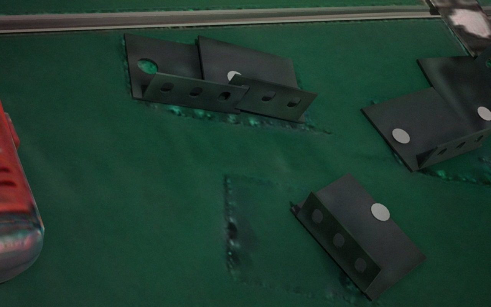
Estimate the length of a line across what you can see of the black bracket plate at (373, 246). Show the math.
Physical size ~ 6.3 cm
Edges: (321, 189), (400, 278)
Apparent size = sqrt((400 - 321)**2 + (278 - 189)**2) = 119 px
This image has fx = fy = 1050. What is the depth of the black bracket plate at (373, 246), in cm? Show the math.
Distance from the camera = focal length * physical size / apparent size = 1050 * 6.3 / 119 = 55.6 cm
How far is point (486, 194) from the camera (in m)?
0.623
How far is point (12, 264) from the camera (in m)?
0.426
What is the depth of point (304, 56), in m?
0.633
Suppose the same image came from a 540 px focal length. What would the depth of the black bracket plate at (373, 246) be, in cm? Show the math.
Distance from the camera = focal length * physical size / apparent size = 540 * 6.3 / 119 = 28.6 cm
